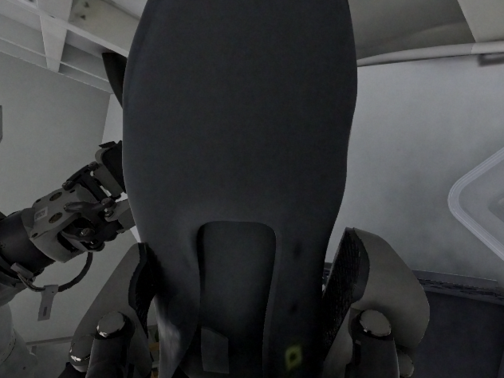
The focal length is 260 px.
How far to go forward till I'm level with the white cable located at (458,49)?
About 18 centimeters.
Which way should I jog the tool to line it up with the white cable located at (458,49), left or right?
Right.
